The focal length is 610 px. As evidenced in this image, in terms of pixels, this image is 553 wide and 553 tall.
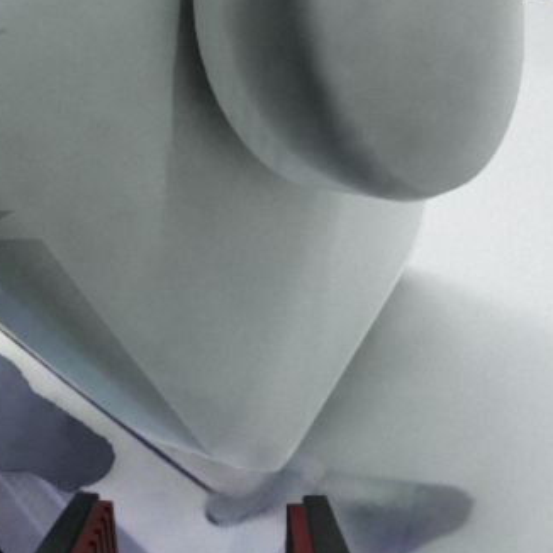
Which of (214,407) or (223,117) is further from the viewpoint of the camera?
(214,407)

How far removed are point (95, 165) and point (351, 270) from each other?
129 millimetres

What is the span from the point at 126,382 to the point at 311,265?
6.6 cm

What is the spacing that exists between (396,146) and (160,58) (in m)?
0.041

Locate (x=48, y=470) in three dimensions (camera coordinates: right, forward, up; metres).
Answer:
(-0.148, 0.356, -0.122)

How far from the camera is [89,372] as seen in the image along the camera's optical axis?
146mm

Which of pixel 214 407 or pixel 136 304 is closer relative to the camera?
pixel 136 304

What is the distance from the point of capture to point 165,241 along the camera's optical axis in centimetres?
11.8

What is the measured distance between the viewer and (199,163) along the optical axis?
11.5cm

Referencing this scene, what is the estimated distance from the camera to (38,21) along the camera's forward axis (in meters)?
0.078

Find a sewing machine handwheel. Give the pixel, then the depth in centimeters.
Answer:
[368, 34], 8.4 centimeters

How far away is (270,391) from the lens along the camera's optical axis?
0.190m

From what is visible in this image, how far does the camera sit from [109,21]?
87 mm

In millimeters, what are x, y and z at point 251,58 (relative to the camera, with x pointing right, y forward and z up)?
(-3, 89, 33)

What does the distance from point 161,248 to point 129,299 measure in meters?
0.012

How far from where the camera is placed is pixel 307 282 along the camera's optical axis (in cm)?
17.8

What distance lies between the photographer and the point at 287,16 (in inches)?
3.16

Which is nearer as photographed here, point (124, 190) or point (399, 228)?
point (124, 190)
